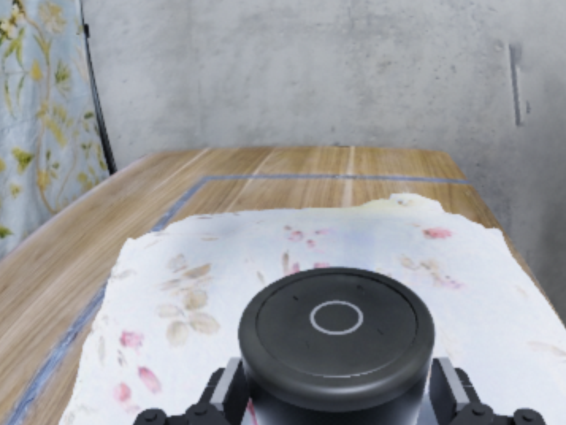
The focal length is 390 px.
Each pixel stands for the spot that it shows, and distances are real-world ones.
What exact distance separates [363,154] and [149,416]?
73.9 centimetres

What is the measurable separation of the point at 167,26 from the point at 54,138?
14.59 inches

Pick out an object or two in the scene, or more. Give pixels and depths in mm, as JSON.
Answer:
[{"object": "black speaker", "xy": [300, 330], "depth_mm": 141}]

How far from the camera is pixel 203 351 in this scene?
0.763 feet

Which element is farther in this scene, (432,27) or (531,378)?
(432,27)

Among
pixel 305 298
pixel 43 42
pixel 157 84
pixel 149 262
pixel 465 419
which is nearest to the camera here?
pixel 465 419

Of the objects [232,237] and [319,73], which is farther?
[319,73]

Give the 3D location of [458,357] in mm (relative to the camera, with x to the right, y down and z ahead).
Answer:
(98, 80, 190)

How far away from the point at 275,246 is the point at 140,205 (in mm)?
386

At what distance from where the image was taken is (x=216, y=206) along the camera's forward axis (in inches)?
22.78

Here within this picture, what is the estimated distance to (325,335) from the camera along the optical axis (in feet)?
0.450

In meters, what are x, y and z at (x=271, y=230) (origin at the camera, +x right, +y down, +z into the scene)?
(-0.010, 0.016, 0.336)

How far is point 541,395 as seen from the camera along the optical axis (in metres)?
0.150

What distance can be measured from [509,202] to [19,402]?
99.7cm

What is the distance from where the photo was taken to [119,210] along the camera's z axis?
60.9 centimetres

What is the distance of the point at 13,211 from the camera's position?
54.8cm

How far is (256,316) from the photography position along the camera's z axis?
5.92 inches

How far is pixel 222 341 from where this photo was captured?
23.7 centimetres
